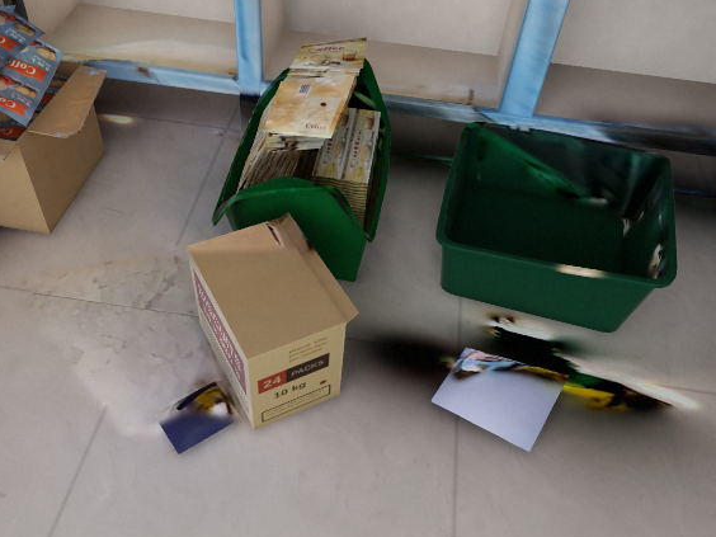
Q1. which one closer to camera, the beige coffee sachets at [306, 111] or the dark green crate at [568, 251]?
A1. the beige coffee sachets

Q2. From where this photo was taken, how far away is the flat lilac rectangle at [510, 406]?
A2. 116 centimetres

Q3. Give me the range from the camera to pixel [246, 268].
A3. 111 centimetres

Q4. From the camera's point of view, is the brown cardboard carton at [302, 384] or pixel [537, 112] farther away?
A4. pixel [537, 112]

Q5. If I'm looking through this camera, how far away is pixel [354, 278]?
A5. 139 centimetres

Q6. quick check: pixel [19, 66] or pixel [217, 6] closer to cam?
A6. pixel [19, 66]

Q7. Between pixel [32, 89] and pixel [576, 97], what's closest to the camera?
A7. pixel [32, 89]

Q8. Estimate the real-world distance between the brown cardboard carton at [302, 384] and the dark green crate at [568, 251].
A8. 72 centimetres

